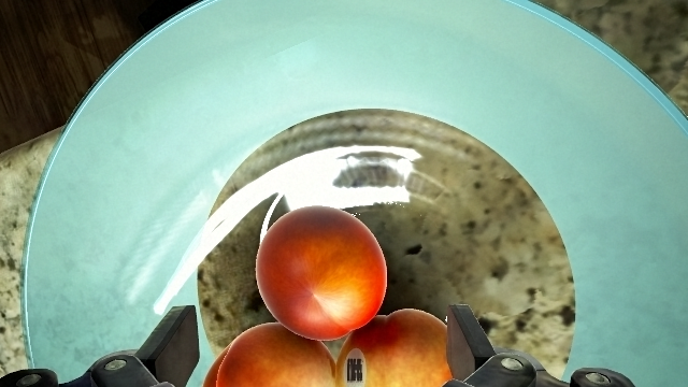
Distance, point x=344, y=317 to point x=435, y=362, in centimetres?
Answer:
roughly 4.7 cm
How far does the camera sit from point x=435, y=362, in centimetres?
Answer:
roughly 22.3 cm
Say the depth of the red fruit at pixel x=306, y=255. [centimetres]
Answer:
roughly 22.1 cm
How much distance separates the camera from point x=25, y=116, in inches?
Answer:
roughly 57.1 in
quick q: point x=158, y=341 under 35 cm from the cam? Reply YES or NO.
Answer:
YES
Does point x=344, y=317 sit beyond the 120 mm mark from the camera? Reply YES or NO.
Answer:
YES
